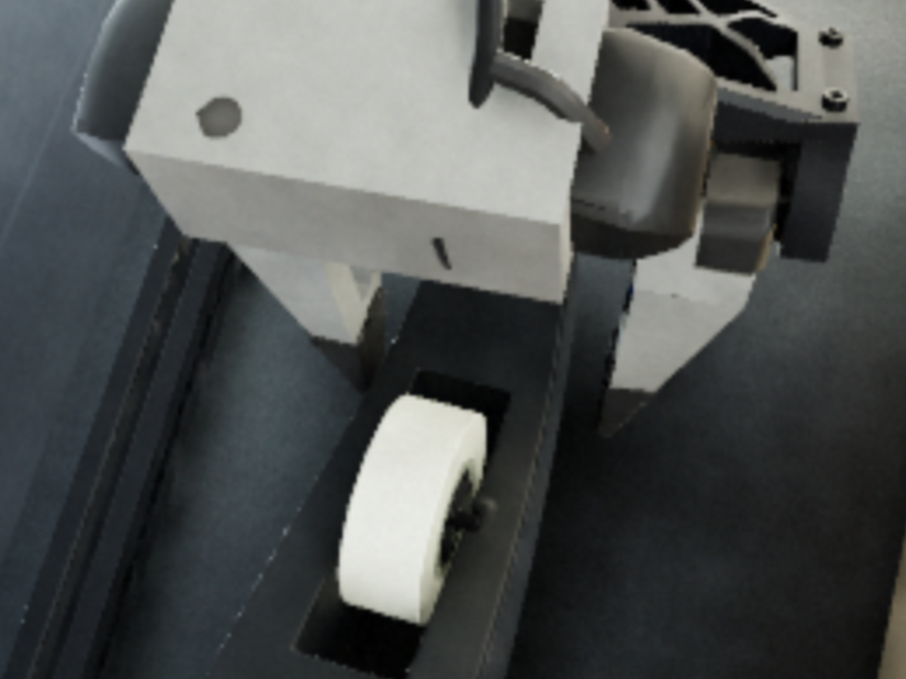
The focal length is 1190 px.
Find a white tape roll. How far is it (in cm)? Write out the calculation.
Pixel: (428, 502)
Edge pixels: (384, 614), (444, 406)
Span in the image = sqrt((444 - 384)^2 + (614 - 406)^2) = 216 px
Actual span ≈ 4.8 cm
Depth = focal length * actual span / span in the image = 1190 * 4.8 / 216 = 26.4 cm
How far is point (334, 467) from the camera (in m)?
0.29
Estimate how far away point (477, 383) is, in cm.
30.7
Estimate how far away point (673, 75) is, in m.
0.16
